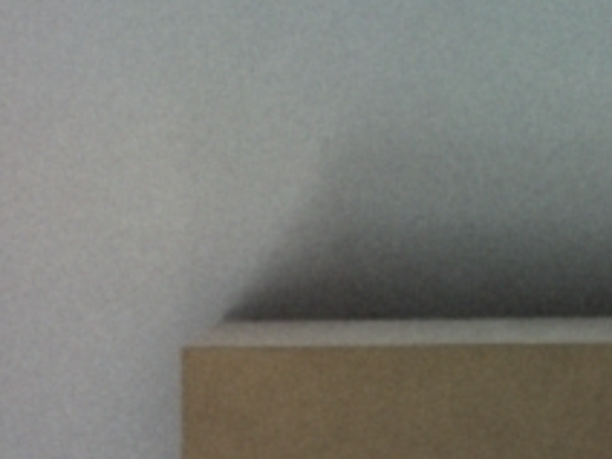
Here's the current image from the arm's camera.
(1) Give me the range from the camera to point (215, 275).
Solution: 22.3 centimetres
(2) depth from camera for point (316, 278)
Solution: 22.3 centimetres
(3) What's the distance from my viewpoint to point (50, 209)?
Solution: 22.5 centimetres
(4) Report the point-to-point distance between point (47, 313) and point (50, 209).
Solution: 1.7 centimetres
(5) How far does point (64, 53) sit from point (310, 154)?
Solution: 4.3 centimetres
